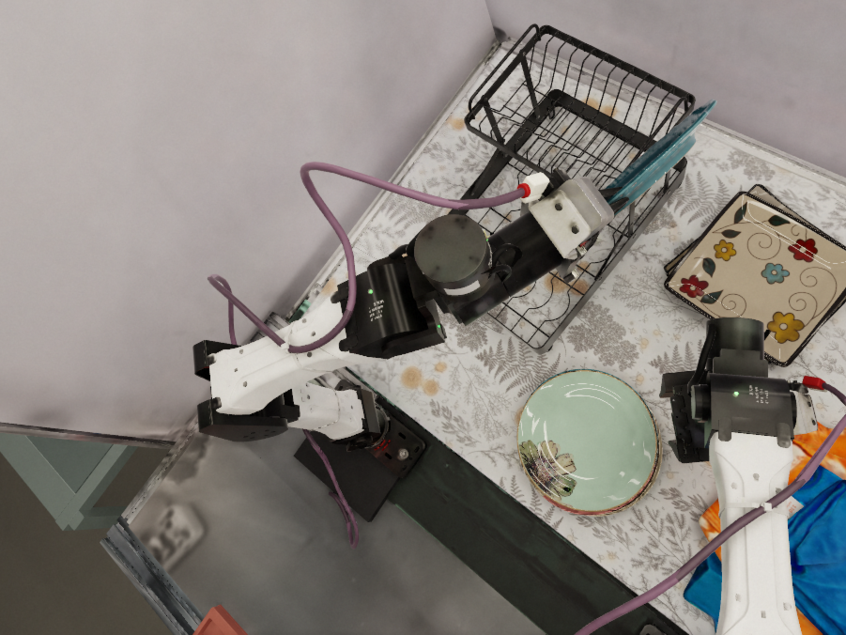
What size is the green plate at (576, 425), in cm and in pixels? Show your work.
Actual span ≈ 20.0 cm
Edge pixels: (586, 370), (586, 511)
Span in the image = 511 − 370 = 141 px
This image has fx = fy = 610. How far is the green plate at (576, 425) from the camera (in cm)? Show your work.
Depth = focal length × actual span ÷ span in the image = 610 × 20.0 ÷ 141 = 86.5 cm
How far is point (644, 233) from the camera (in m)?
1.045
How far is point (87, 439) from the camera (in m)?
0.994
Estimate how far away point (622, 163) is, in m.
1.098
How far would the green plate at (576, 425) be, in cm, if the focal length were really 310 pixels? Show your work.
Depth = focal length × actual span ÷ span in the image = 310 × 20.0 ÷ 141 = 44.0 cm
